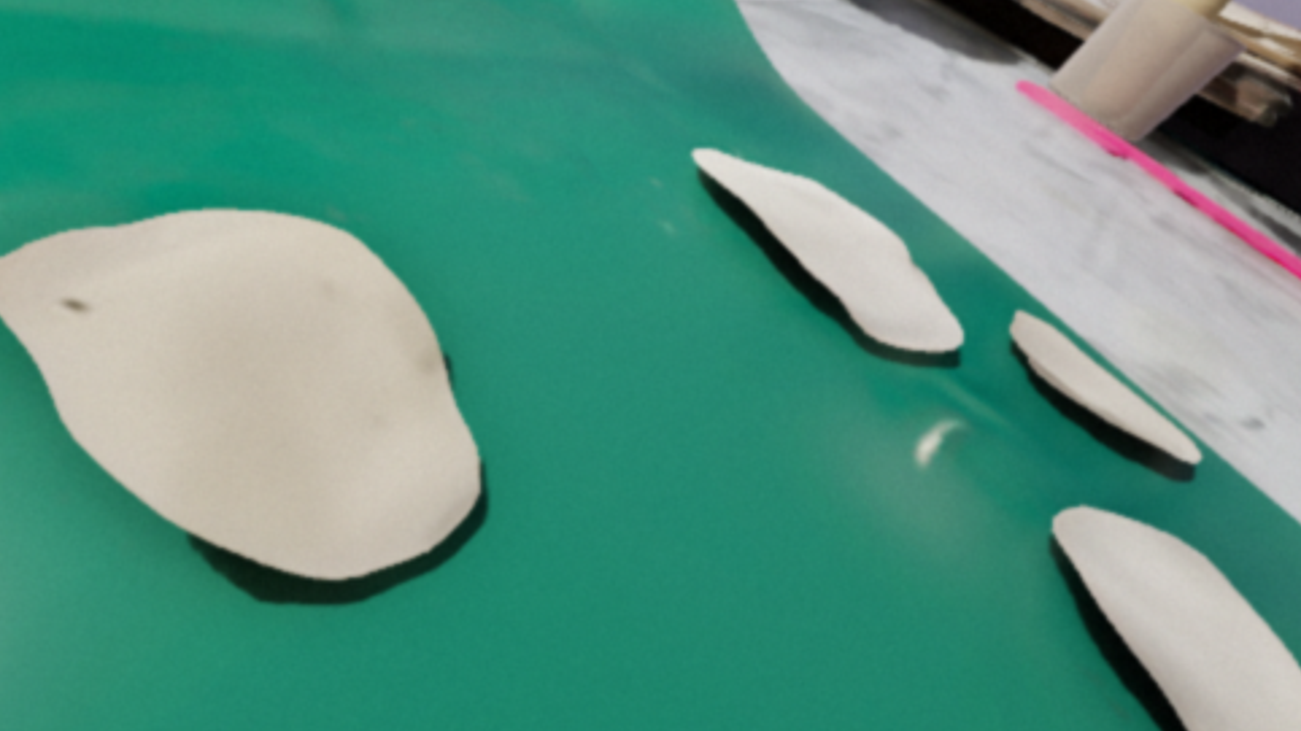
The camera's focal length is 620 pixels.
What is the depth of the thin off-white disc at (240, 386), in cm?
7.0
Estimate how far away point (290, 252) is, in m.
0.08
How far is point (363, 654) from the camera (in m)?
0.06
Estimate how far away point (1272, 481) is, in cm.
15.4
